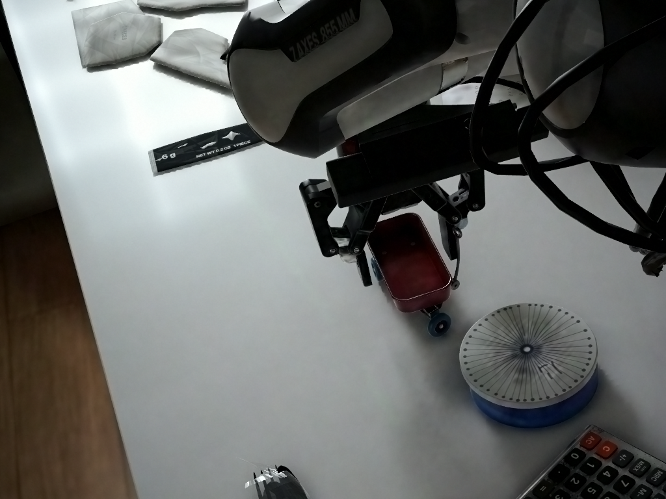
From this vantage point, how far off is the white round disc at column 538, row 362, in cm?

104.1 centimetres

What distance separates the flat black strip at column 206, row 149 from the camera, in cm?

135.5 centimetres

If I'm looking through this camera, how far away is point column 376, row 260, in cm?

113.8 centimetres

please estimate depth for the white wrapper at column 108, row 25
[cm]

154.5 centimetres

Would you say the red toy wagon at column 406, row 269 is behind point column 16, row 383, depth-wise, from the camera's view? (Y/N)

N

Would you say point column 490, row 332 or point column 45, row 190 is farther from the camera?

point column 45, row 190

Point column 608, row 209 nearer to the lens than point column 611, row 478? (Y/N)

N

how far away is point column 136, row 165 from the camera in this shot
[cm]

136.1 centimetres

